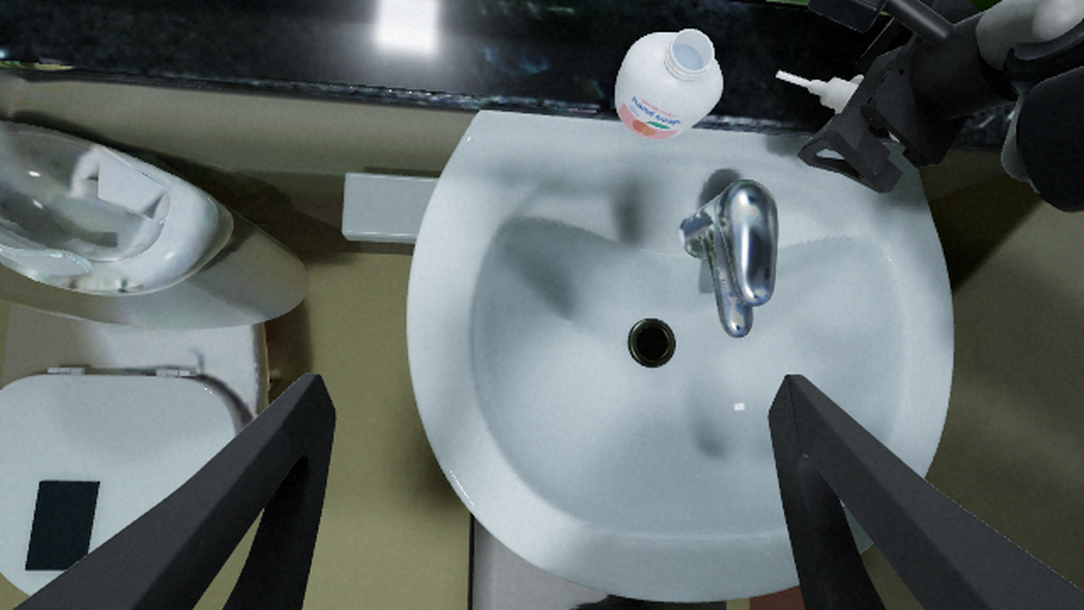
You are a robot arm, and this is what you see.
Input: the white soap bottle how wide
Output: Approx. 8.9 centimetres
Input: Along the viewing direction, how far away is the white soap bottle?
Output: Approx. 44.8 centimetres
